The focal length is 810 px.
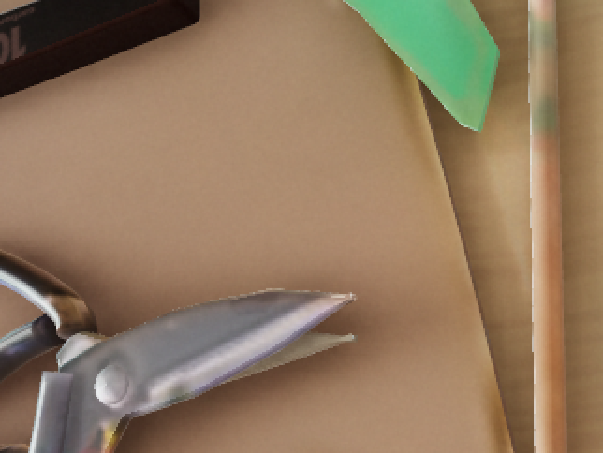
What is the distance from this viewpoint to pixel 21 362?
19.5 centimetres

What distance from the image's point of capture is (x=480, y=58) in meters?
0.169

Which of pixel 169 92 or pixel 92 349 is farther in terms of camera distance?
pixel 169 92

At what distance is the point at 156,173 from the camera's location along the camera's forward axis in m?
0.201

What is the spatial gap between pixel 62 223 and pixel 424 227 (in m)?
0.093

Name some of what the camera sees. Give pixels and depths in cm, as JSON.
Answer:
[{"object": "wooden stick", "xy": [544, 161], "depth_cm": 16.1}, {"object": "scissors", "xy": [96, 377], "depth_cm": 18.1}]

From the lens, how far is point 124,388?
0.176 metres

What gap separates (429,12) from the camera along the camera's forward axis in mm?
177

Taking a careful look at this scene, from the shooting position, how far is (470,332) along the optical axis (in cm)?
16.0

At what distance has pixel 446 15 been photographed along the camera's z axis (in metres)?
0.175

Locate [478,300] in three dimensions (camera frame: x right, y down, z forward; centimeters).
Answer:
(3.6, 1.5, 16.3)

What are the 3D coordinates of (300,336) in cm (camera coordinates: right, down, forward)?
(0.0, 2.2, 16.1)

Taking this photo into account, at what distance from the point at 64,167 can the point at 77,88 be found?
0.84 inches

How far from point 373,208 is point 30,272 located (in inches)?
3.24

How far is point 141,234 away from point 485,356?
87mm

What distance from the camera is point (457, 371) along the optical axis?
0.523 ft
